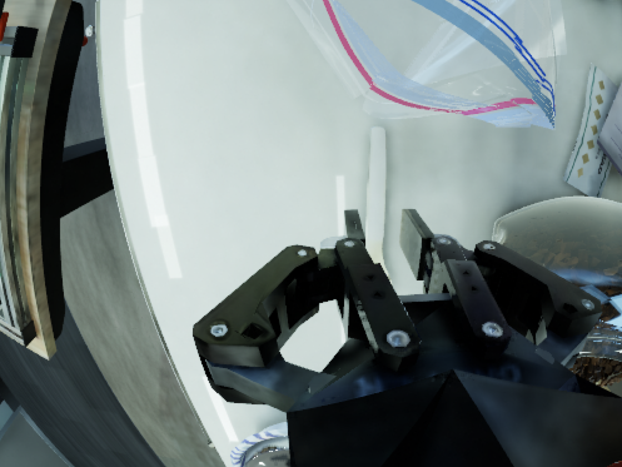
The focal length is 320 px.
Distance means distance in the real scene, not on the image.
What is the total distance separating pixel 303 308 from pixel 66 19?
1.500 ft

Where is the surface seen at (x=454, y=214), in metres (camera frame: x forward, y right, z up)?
(0.226, 0.108, 0.014)

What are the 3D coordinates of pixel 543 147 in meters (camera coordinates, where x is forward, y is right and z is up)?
(0.204, 0.184, 0.069)

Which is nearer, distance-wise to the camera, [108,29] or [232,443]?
[108,29]

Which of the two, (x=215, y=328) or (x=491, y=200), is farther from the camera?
(x=491, y=200)

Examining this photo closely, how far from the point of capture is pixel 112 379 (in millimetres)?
1512

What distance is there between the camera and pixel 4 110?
9.54 inches

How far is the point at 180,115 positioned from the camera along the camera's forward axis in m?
0.199

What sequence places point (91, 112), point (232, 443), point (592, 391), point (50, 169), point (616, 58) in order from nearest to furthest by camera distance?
point (592, 391), point (616, 58), point (232, 443), point (50, 169), point (91, 112)

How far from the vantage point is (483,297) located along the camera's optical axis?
84 mm

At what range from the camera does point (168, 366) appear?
56.51 inches

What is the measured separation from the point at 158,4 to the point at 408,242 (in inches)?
8.84

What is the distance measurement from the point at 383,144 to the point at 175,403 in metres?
1.886

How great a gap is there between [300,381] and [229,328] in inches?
0.94

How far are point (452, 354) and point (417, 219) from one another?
8.7 centimetres

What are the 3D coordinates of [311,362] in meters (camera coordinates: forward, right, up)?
(0.280, 0.000, -0.118)

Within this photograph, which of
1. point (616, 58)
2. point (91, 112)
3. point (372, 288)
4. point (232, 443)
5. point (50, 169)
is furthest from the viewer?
point (91, 112)

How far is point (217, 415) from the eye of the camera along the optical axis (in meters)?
0.316

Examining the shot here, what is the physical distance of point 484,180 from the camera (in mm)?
216

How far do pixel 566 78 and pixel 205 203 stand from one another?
301 millimetres

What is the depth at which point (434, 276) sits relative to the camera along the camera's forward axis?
11.5 cm

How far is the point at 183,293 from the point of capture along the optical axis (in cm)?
25.3
